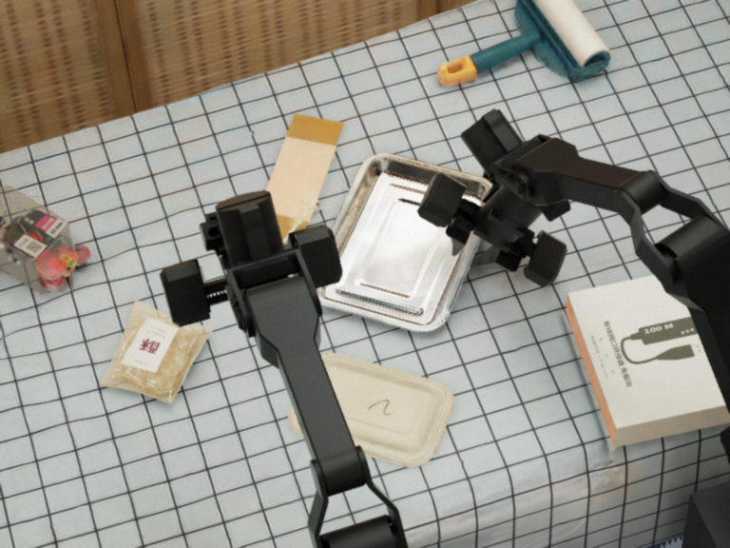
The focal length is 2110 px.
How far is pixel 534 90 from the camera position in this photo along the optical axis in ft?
9.201

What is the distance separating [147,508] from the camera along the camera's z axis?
2.446m

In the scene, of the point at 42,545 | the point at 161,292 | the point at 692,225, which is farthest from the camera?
the point at 161,292

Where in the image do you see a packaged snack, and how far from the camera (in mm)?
(144, 354), 2533 mm

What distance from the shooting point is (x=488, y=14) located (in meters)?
2.889

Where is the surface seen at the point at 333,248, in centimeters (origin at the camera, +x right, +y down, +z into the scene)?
(-3.3, -2.6, 221.4)

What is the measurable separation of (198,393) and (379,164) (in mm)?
405

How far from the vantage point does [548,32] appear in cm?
282.2

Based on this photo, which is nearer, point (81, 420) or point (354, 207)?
point (81, 420)

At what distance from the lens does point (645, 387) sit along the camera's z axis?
97.08 inches

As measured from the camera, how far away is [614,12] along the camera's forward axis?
288.2 centimetres

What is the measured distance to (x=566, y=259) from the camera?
8.647ft

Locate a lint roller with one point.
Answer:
(536, 25)

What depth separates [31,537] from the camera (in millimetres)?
2430

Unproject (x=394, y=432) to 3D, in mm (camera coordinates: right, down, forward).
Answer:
(35, 186, 2481)

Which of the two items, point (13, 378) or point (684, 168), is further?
point (684, 168)

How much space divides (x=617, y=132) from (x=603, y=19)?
0.664 ft

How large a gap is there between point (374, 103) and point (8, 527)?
765 millimetres

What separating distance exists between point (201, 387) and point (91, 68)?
0.771 meters
